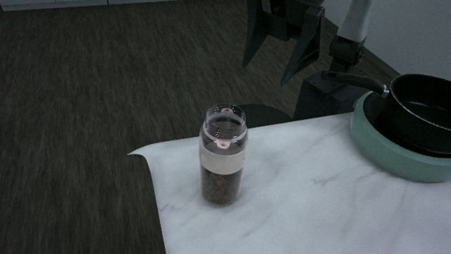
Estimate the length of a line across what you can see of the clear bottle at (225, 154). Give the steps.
Physical span ~ 7.9 cm
Endpoints: (198, 153), (245, 156)
Span in pixels = sqrt((245 - 198)**2 + (156 - 153)**2) = 47 px
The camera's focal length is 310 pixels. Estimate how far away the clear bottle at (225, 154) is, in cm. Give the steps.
Depth = focal length * physical span / span in pixels = 310 * 7.9 / 47 = 52.1 cm
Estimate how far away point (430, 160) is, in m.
0.63
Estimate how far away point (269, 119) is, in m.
1.58
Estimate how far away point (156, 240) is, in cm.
130.1
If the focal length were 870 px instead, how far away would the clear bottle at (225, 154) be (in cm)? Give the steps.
Depth = focal length * physical span / span in pixels = 870 * 7.9 / 47 = 146.2 cm
